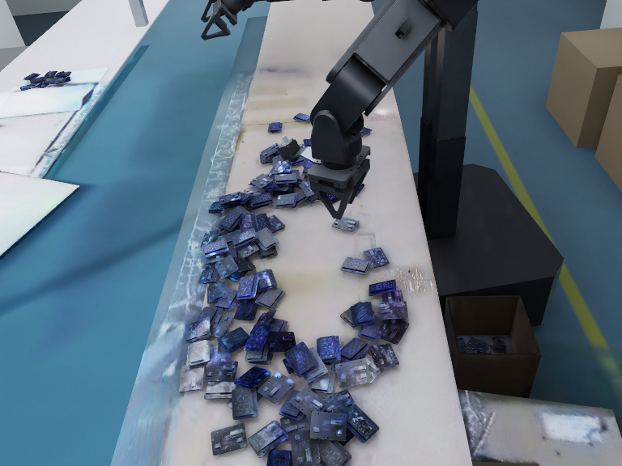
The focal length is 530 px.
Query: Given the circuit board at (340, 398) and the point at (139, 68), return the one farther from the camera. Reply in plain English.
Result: Of the pair the circuit board at (340, 398) and the point at (139, 68), the one farther out is the point at (139, 68).
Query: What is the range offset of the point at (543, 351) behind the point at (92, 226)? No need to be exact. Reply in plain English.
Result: Seen from the camera, the point at (543, 351) lies further off than the point at (92, 226) by about 0.5 m.
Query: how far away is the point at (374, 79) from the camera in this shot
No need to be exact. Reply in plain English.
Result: The point at (374, 79) appears at a camera distance of 0.7 m.
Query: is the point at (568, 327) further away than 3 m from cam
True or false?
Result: false
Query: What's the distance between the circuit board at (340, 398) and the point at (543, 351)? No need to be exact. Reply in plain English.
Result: The point at (543, 351) lies at a distance from the circuit board at (340, 398) of about 1.1 m.
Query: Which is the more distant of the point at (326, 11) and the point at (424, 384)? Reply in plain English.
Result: Looking at the point at (326, 11) and the point at (424, 384), the one further back is the point at (326, 11).
